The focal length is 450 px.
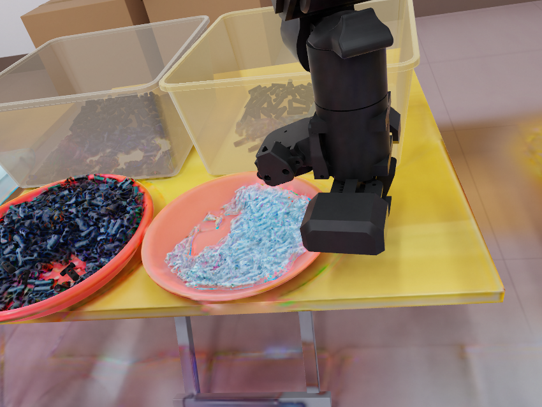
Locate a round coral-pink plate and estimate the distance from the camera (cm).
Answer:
(163, 230), 49.9 cm

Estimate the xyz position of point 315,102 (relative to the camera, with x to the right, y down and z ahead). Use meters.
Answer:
(0.035, -0.078, 0.352)

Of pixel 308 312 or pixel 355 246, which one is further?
pixel 308 312

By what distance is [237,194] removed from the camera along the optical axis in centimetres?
53.5

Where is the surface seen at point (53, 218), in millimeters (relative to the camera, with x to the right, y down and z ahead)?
(-250, 17, 520)

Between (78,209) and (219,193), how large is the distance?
167 millimetres

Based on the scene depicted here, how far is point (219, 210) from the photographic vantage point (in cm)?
53.3

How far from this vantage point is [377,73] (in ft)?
1.057

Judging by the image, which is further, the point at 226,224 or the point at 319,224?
the point at 226,224

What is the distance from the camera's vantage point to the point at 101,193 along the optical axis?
1.812 ft

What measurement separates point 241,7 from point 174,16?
327mm

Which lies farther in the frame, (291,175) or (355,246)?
(291,175)

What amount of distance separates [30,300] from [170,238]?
5.77 inches

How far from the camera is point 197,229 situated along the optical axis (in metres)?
0.511

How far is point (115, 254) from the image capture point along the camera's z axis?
1.547 ft

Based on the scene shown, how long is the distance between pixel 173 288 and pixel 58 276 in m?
0.163

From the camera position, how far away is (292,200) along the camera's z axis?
0.497m

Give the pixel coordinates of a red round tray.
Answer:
[118,263]

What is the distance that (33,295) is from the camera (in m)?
0.459
